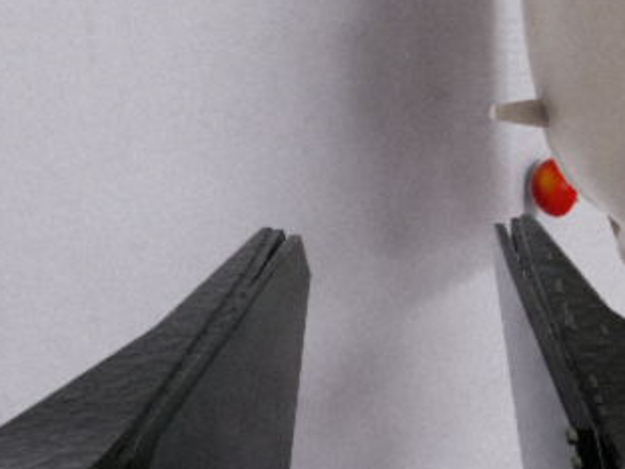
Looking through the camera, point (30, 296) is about 290 millimetres away.
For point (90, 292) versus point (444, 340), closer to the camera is point (90, 292).
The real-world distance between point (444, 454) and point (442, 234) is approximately 89 millimetres.
